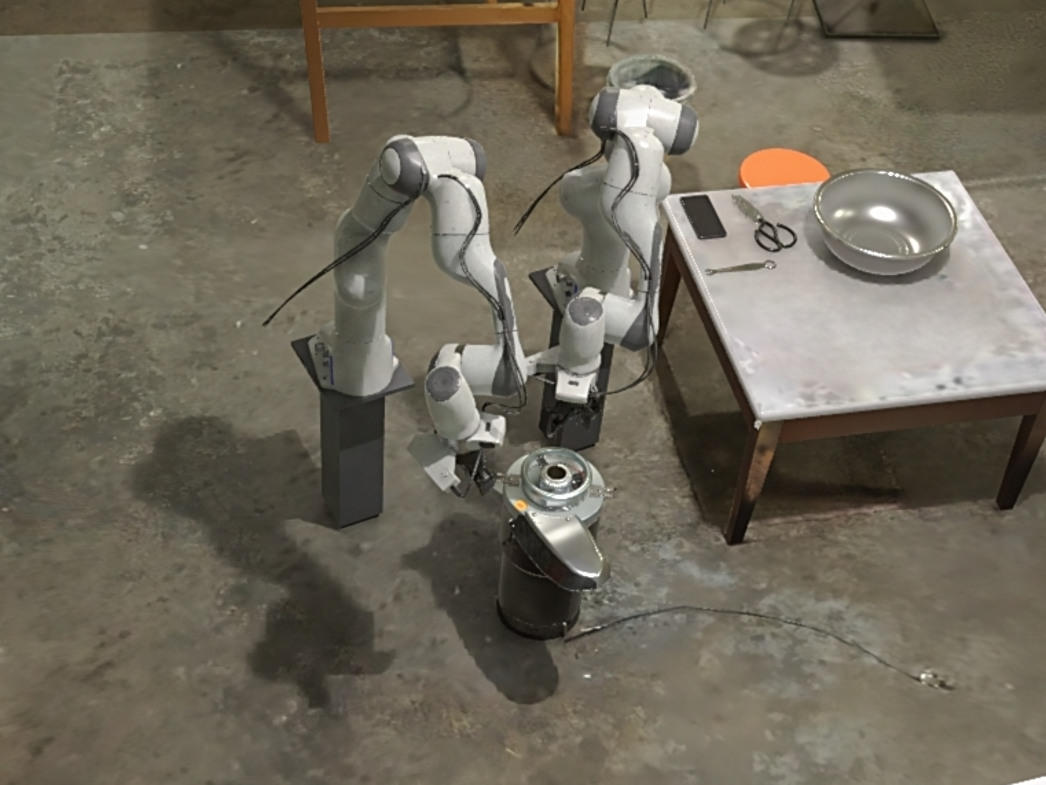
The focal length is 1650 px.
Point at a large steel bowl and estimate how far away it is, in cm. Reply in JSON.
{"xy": [902, 204], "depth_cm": 412.7}
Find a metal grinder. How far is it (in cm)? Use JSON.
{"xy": [562, 494], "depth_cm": 348.9}
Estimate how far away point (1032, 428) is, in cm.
393.6
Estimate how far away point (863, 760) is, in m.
3.640
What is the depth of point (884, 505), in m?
4.155
